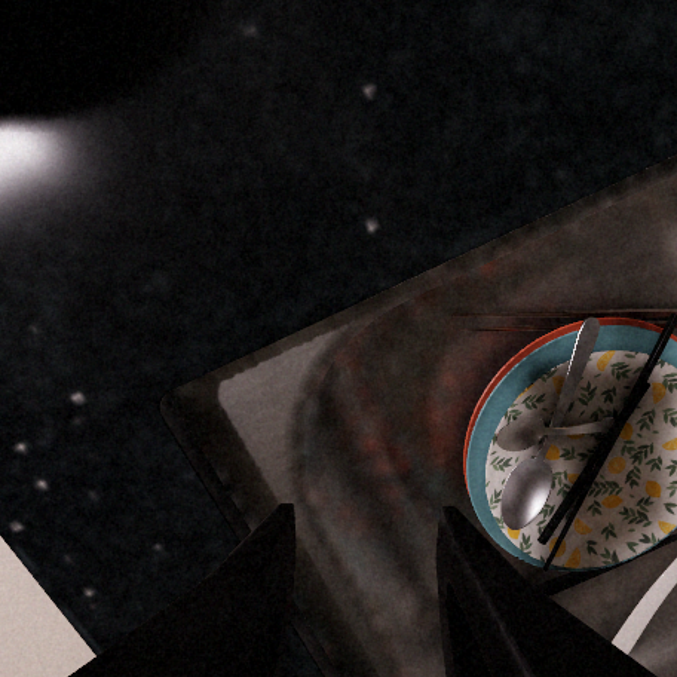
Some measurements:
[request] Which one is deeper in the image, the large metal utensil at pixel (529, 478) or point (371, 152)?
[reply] large metal utensil at pixel (529, 478)
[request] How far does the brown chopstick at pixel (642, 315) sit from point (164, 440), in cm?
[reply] 39.8
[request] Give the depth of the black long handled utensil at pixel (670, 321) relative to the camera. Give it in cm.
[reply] 41.0
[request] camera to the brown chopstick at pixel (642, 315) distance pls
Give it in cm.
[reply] 44.0
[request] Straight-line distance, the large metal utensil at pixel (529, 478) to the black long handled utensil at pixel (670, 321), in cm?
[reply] 16.7
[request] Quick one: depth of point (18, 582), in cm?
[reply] 115.6
